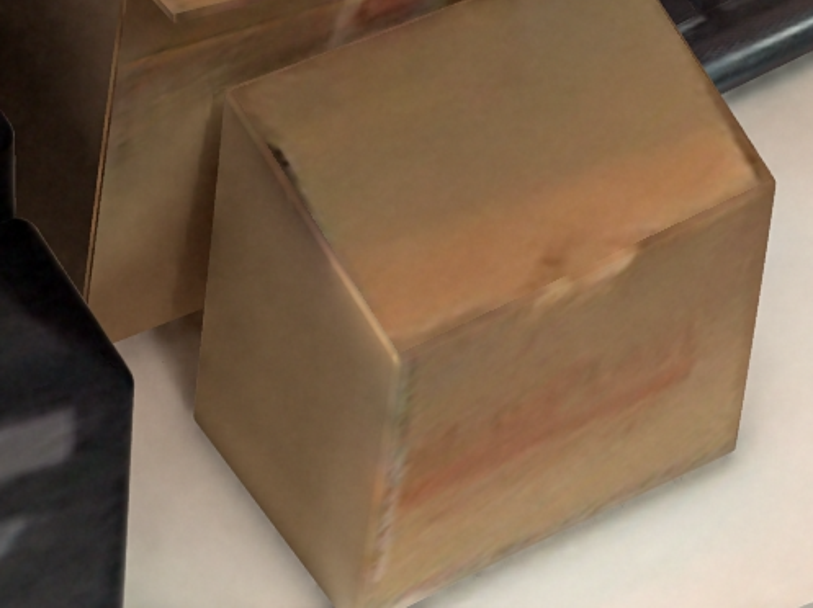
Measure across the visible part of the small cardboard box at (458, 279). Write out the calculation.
Actual size: about 19.0 cm
Edges: (194, 406), (750, 141)
Apparent size = sqrt((750 - 194)^2 + (406 - 141)^2) = 616 px
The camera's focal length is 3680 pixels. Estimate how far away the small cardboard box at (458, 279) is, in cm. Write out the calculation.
Distance from the camera = focal length * actual size / apparent size = 3680 * 19.0 / 616 = 113.5 cm
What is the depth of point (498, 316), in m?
1.026
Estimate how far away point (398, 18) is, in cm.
108.8
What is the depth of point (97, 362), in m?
0.964
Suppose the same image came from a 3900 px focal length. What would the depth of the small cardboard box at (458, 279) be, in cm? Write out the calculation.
Distance from the camera = focal length * actual size / apparent size = 3900 * 19.0 / 616 = 120.3 cm
